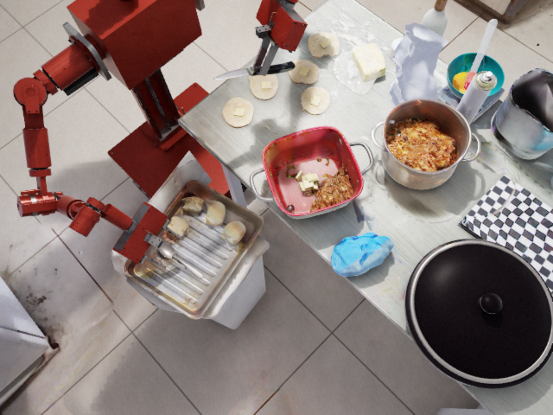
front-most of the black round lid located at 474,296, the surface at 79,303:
the black round lid located at 474,296
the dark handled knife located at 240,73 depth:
1.26 metres
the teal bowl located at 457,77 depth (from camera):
1.48 metres
